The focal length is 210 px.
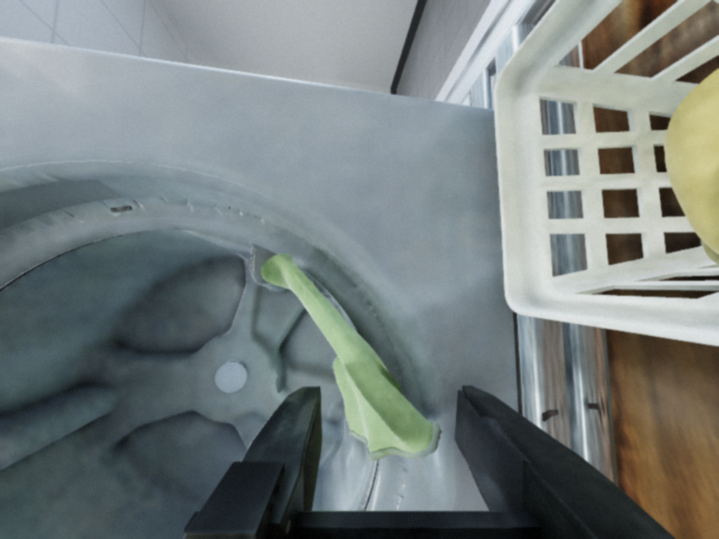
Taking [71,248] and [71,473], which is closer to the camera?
[71,248]

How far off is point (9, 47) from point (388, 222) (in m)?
0.170

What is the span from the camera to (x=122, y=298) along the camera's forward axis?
0.172 meters

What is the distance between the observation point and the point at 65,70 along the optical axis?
0.087 meters

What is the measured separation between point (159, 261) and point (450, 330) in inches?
8.46

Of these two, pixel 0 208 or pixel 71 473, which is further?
pixel 71 473

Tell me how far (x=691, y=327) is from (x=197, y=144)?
0.163 meters

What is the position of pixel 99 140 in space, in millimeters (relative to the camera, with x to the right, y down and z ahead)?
(-107, -53, 86)

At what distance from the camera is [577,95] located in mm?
82

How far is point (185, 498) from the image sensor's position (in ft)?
0.592

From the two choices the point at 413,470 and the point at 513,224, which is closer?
the point at 513,224

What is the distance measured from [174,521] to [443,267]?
281mm

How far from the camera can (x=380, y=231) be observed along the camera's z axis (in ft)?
0.330

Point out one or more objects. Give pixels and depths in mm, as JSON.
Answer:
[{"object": "white basket", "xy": [537, 67], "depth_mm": 81}, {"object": "green cloth", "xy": [386, 416], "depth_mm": 74}]

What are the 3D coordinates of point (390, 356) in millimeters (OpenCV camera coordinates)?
(19, 52, 124)

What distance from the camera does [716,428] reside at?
7.2 cm

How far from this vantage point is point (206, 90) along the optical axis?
0.094m

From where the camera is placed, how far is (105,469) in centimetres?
16.5
